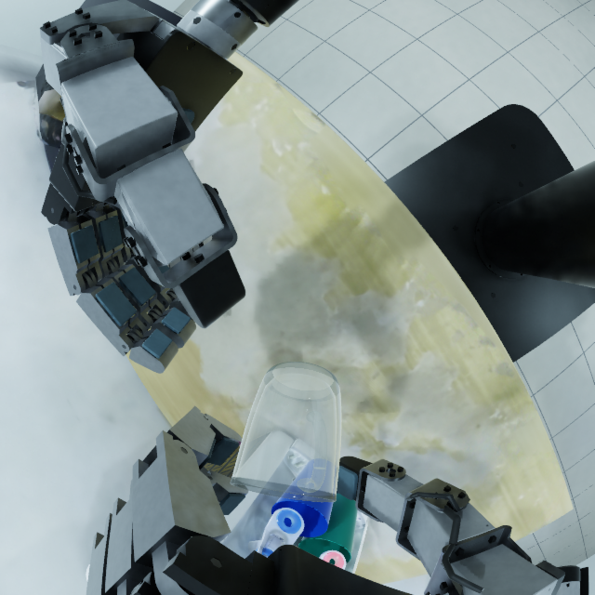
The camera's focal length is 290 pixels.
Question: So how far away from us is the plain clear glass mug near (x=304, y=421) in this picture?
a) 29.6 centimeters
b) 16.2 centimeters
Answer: b)

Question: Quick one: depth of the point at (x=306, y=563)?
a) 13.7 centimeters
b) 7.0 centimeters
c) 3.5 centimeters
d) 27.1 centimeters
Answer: b)

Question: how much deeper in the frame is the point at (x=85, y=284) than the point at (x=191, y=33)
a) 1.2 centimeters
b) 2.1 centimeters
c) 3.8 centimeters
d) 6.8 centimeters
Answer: d)

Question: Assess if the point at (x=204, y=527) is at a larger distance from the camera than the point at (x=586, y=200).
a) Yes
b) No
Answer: b)

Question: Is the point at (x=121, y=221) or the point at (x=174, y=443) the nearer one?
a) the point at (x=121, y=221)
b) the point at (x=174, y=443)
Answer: b)

